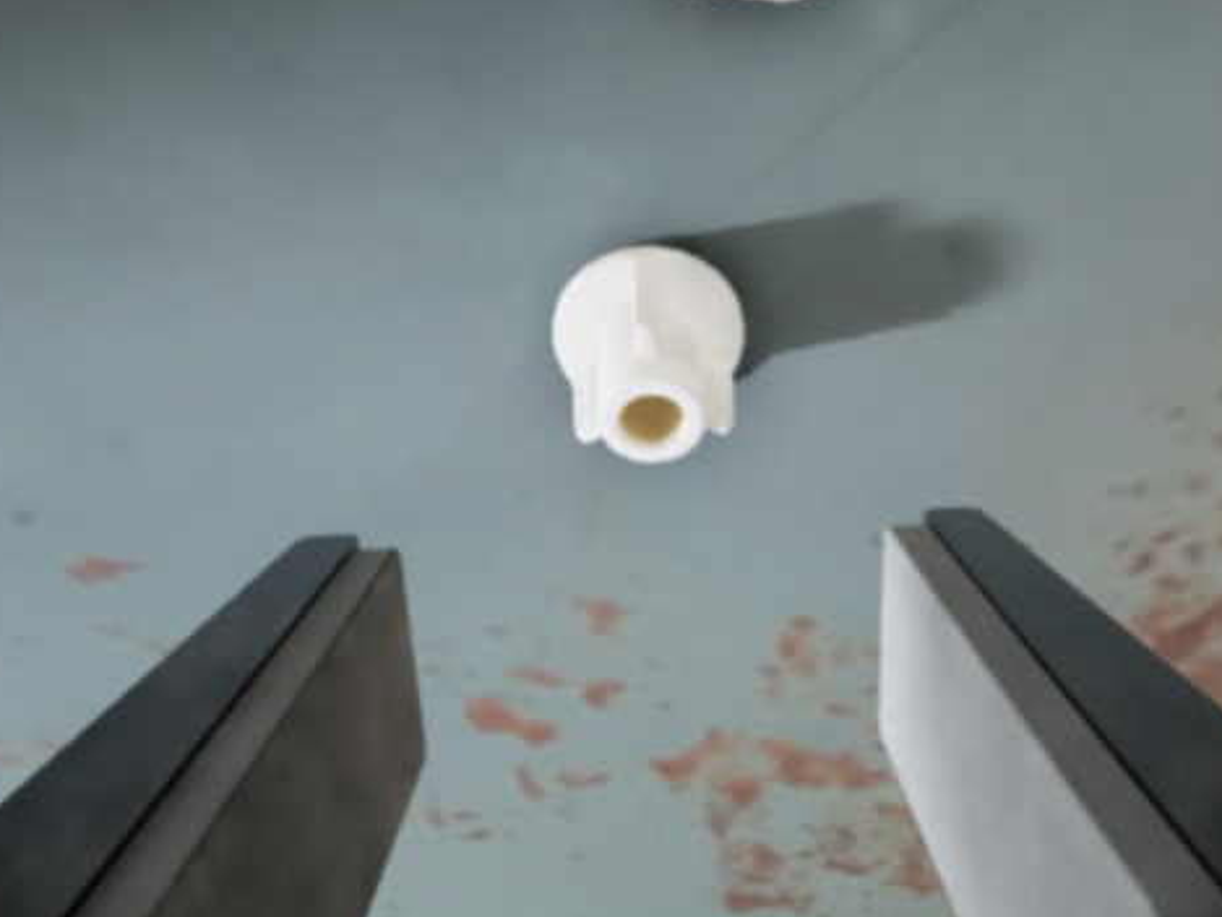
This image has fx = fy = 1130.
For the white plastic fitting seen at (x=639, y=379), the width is 2 centimetres.
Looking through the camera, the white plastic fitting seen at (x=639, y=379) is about 13 centimetres away.
